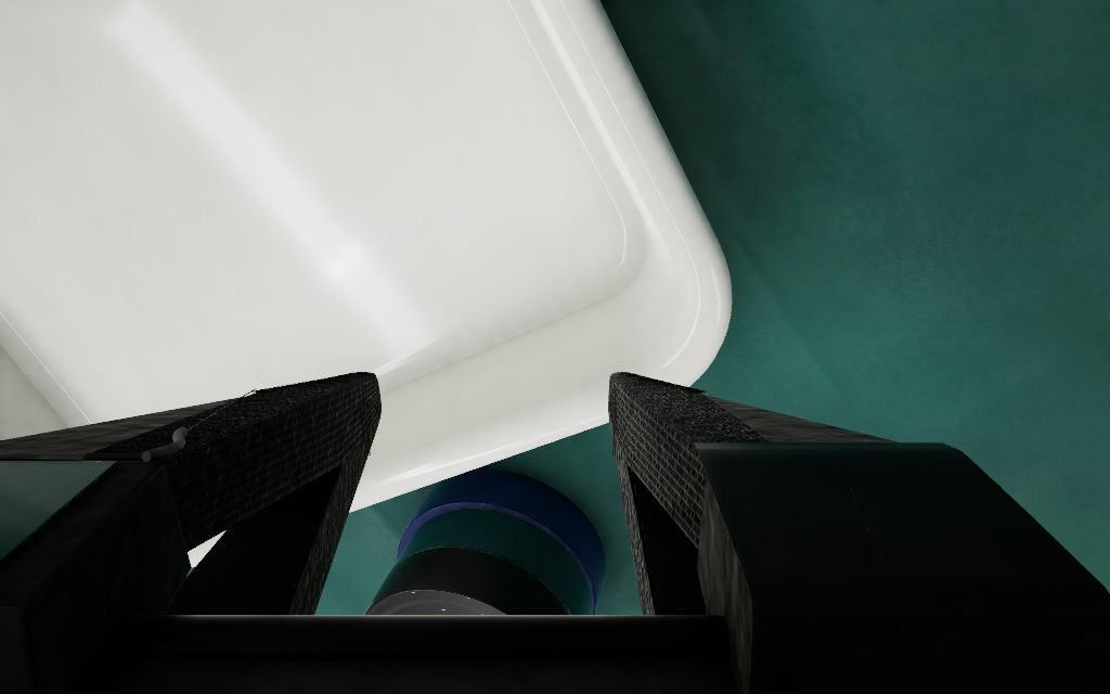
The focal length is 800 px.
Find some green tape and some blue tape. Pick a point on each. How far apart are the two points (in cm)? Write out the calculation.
Green tape: at (495, 531), depth ≈ 26.1 cm
Blue tape: at (538, 498), depth ≈ 27.7 cm
Offset across the image ≈ 1.6 cm
Depth offset = 27.7 - 26.1 = 1.6 cm
Straight-line distance = √(offset across the image² + depth offset²) = √(1.6² + 1.6²) = 2.3 cm
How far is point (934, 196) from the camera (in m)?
0.21
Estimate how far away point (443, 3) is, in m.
0.21
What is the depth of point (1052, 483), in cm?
23.7
